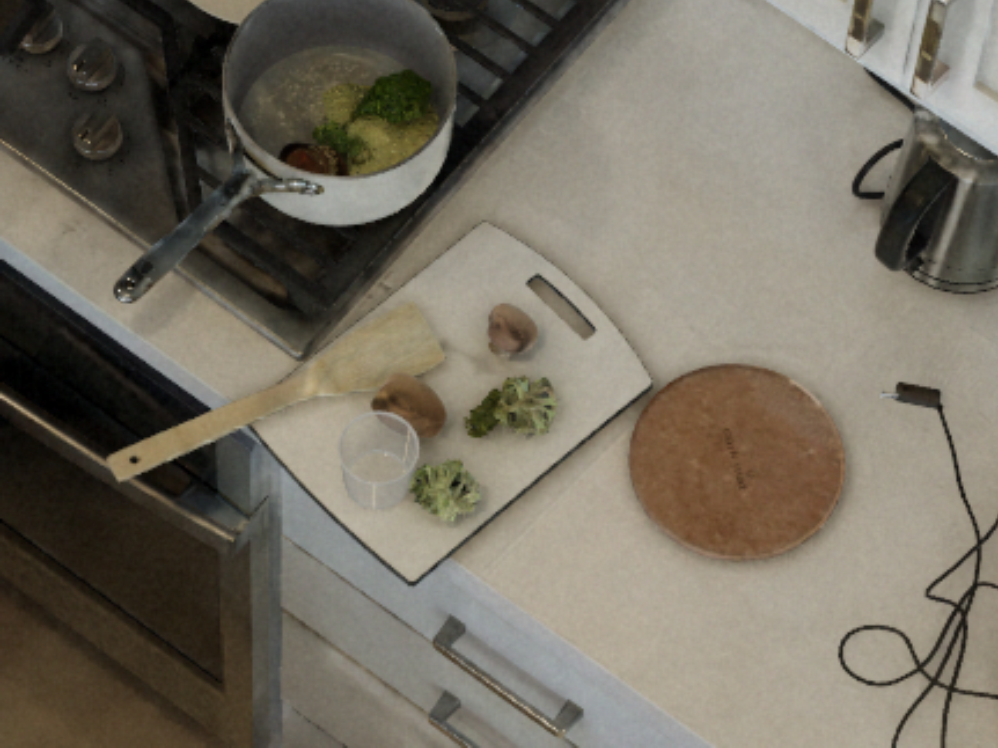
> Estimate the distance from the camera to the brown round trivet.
13.6 ft or so.
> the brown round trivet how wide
Probably around 0.6 ft.
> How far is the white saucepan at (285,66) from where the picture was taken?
I'd estimate 13.9 ft.
